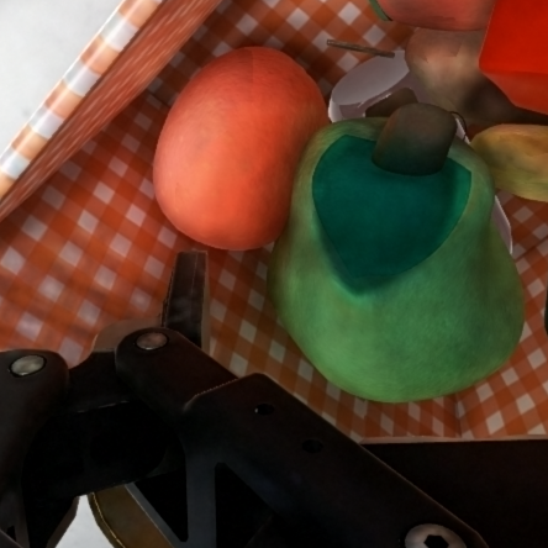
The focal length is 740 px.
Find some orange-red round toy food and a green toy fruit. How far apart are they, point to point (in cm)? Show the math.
Orange-red round toy food: pixel (204, 138), depth ≈ 18.1 cm
Green toy fruit: pixel (438, 309), depth ≈ 16.7 cm
Offset across the image ≈ 6.6 cm
Depth offset = 18.1 − 16.7 = 1.4 cm
Distance = √(offset across the image² + depth offset²) = √(6.6² + 1.4²) = 6.7 cm
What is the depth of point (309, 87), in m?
0.188
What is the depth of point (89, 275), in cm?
17.7
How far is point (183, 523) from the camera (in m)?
0.110
